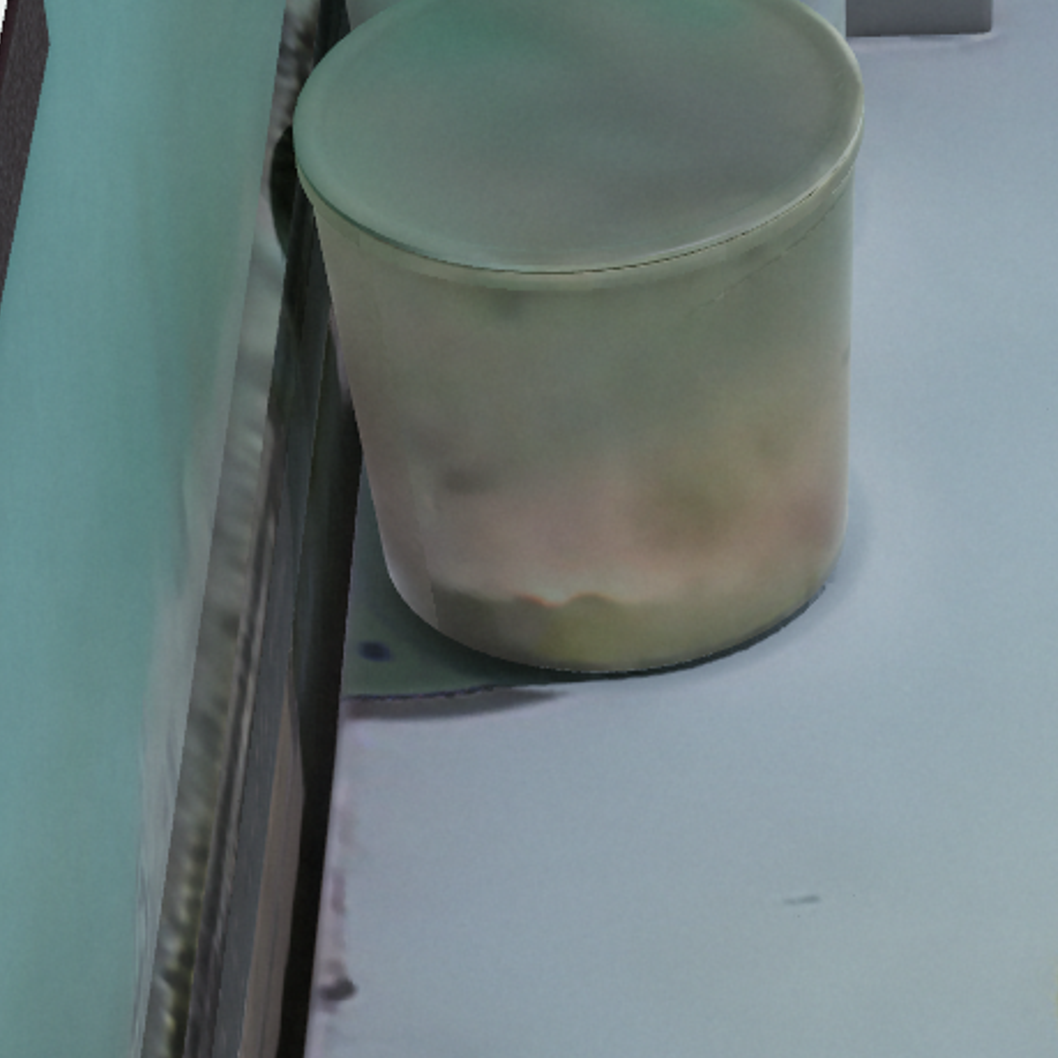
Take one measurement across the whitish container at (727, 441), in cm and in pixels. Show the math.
Actual size ≈ 22.4 cm
Edge pixels: (357, 420), (850, 384)
Size in pixels = √((850 - 357)² + (420 - 384)²) = 494 px
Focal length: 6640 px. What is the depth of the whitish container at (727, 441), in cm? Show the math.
Distance from the camera = focal length × actual size / size in pixels = 6640 × 22.4 / 494 = 301.1 cm
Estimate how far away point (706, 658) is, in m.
3.052
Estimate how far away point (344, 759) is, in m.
3.007
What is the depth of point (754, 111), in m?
2.970
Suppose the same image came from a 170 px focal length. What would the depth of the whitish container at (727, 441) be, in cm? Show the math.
Distance from the camera = focal length × actual size / size in pixels = 170 × 22.4 / 494 = 7.7 cm
